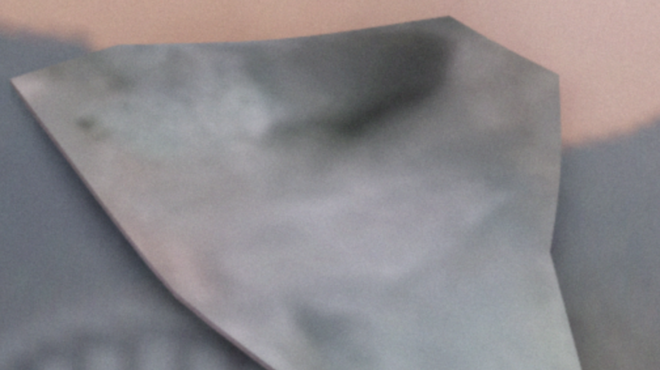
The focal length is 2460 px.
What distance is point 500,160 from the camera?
0.433 metres

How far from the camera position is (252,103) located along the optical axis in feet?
1.434

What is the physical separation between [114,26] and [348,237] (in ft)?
0.216

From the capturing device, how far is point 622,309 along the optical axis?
1.367ft

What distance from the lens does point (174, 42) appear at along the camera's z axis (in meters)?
0.450

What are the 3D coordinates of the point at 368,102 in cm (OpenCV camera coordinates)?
(0.7, -1.5, 44.0)

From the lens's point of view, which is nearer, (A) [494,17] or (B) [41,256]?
(B) [41,256]

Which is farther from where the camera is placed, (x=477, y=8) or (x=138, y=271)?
(x=477, y=8)

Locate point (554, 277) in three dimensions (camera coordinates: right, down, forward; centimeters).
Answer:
(3.8, 1.6, 41.5)

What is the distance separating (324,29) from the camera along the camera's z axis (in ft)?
1.494

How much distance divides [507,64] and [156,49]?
64 millimetres

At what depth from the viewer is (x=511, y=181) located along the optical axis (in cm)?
43.0

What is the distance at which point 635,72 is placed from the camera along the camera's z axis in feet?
1.501

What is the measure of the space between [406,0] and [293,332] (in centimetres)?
8.8

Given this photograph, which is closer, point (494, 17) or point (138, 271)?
point (138, 271)

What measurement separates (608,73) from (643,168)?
0.024 meters

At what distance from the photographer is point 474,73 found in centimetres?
44.8

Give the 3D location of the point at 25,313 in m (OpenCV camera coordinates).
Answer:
(-0.050, 0.021, 0.404)

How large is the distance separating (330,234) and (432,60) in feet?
0.158

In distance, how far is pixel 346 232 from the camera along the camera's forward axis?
1.372 ft

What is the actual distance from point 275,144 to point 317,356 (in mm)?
48
